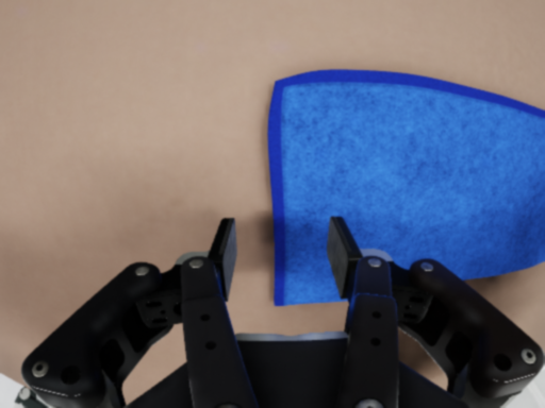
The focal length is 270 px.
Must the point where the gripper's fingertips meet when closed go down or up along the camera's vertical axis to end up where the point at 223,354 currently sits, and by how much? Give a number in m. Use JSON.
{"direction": "down", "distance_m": 0.017}

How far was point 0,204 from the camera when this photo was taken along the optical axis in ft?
0.476

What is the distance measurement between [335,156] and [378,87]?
0.042 meters

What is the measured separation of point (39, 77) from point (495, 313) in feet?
0.797

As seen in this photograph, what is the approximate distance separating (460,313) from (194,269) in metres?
0.085

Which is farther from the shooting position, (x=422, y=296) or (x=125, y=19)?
(x=125, y=19)

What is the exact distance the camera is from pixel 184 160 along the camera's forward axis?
140 millimetres

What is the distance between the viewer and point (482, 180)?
14.2cm

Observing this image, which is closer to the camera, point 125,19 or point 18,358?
point 125,19

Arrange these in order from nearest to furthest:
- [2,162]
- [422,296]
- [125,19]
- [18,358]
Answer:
[422,296] < [125,19] < [2,162] < [18,358]

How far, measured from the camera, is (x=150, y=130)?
0.433 ft

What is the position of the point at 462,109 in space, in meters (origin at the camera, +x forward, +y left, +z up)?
(0.123, -0.108, 0.053)

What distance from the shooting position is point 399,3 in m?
0.106

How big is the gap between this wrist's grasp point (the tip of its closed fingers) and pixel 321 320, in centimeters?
9.6

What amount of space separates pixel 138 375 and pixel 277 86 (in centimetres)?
29.9

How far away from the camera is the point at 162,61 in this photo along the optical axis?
0.118 m

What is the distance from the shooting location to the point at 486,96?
0.391ft

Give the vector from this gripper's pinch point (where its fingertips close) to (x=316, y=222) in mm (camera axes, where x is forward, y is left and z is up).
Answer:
(13, -20, 4)

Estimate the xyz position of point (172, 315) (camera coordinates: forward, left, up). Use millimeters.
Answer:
(85, 35, -39)

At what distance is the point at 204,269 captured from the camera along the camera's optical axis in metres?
0.086

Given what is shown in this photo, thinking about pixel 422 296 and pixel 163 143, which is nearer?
pixel 422 296

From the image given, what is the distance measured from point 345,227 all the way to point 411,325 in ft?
0.166

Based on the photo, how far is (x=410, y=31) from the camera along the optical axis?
113 millimetres

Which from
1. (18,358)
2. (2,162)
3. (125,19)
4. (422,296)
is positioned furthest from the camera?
(18,358)

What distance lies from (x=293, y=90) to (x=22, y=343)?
43.8 centimetres

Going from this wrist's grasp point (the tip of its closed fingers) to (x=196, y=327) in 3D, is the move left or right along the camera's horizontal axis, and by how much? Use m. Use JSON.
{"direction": "left", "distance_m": 0.023}

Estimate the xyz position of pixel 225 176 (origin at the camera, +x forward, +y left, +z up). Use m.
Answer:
(0.144, 0.025, 0.014)
